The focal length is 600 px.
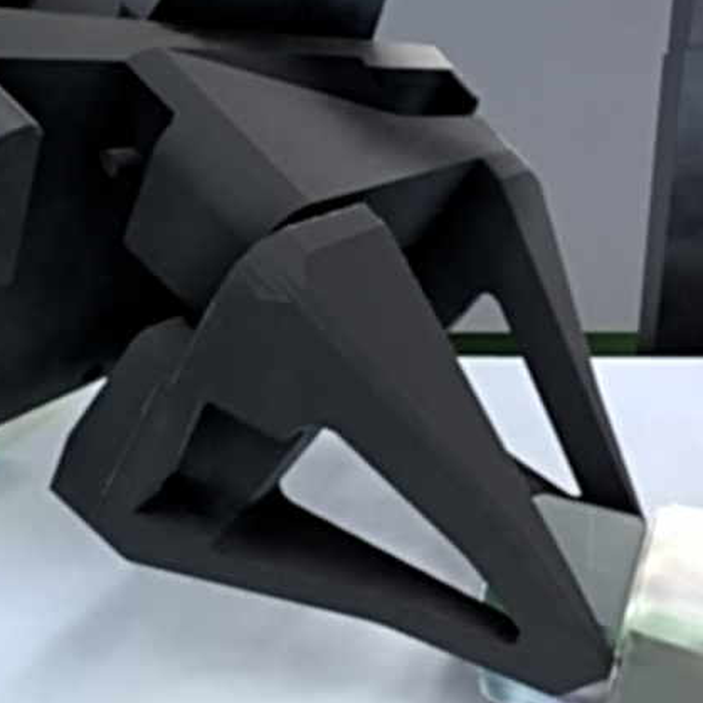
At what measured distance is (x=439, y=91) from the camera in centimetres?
13.2

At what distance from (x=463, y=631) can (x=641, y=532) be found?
0.039m

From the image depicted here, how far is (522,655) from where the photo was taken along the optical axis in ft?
0.283

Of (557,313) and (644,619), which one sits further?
(557,313)

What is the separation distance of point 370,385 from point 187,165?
0.029m

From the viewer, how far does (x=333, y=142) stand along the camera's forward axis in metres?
0.084

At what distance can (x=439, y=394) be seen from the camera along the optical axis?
7.2 centimetres

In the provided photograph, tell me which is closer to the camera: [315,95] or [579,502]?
[315,95]

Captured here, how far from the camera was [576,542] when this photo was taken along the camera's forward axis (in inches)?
3.89

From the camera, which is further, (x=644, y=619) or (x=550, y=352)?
(x=550, y=352)

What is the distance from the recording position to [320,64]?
9.4cm

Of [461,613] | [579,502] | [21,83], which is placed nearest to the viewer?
[21,83]

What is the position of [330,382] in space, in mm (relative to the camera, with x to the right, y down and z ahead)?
(-1, 4, 67)

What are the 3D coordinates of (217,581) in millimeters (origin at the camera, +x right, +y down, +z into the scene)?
(-20, 38, 100)

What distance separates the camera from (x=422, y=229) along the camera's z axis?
0.114 meters

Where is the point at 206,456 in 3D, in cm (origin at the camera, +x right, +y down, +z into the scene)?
(-1.9, 1.6, 9.1)

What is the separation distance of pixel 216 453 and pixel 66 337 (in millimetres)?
30

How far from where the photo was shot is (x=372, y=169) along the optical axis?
3.31 inches

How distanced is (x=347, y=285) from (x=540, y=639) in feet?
0.197

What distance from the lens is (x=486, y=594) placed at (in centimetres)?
9.4

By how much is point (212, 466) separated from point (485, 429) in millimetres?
41

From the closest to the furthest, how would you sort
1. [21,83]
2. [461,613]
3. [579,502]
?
1. [21,83]
2. [461,613]
3. [579,502]
